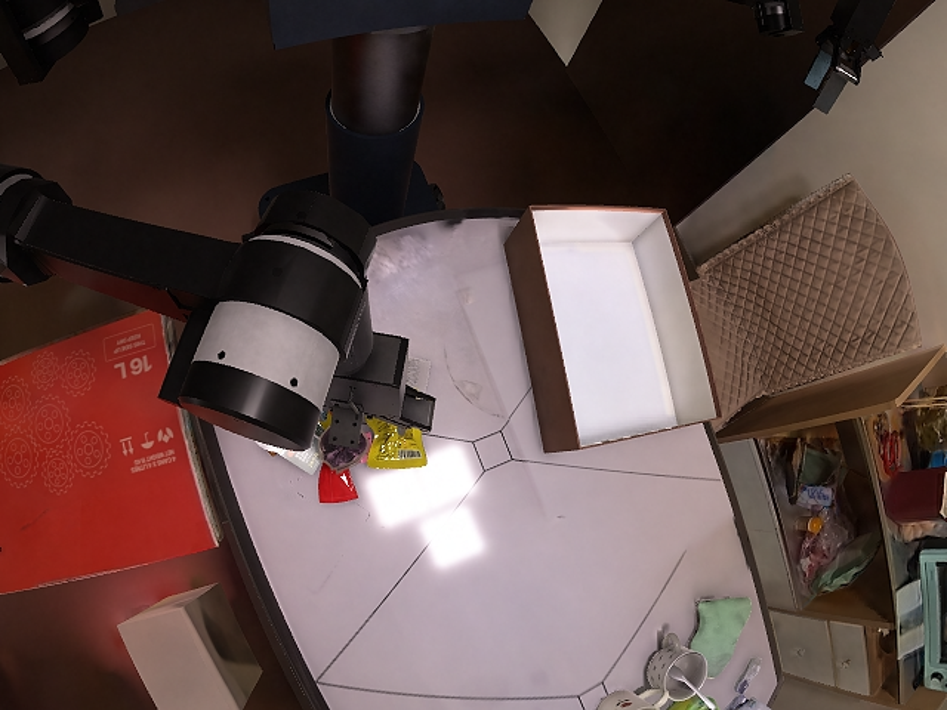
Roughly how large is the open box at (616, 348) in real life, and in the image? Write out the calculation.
Actual span: about 36.8 cm
Endpoints: (587, 205), (634, 437)
Span in the image = sqrt((634 - 587)^2 + (437 - 205)^2) = 237 px
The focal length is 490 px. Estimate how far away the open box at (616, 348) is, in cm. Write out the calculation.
Distance from the camera = focal length * actual span / span in the image = 490 * 36.8 / 237 = 76.1 cm
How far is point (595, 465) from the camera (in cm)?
71.2
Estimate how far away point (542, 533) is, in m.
0.668
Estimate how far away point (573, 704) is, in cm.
60.5
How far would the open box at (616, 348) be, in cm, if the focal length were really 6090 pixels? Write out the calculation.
Distance from the camera = focal length * actual span / span in the image = 6090 * 36.8 / 237 = 945.6 cm
